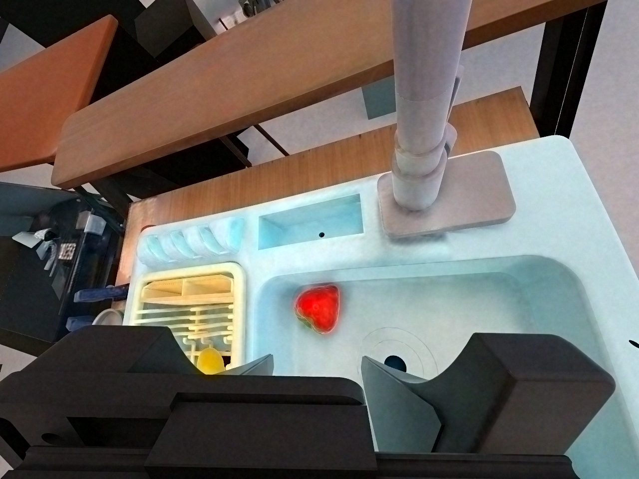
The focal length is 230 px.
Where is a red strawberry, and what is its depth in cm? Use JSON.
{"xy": [307, 308], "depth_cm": 19.2}
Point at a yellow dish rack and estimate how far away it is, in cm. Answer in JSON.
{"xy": [223, 284], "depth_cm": 22.2}
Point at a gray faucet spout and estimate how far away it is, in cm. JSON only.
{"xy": [425, 110], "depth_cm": 8.0}
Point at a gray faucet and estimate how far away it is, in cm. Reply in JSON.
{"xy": [464, 187], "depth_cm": 15.0}
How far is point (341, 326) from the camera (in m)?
0.221
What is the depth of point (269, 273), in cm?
19.4
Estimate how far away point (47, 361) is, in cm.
4.1
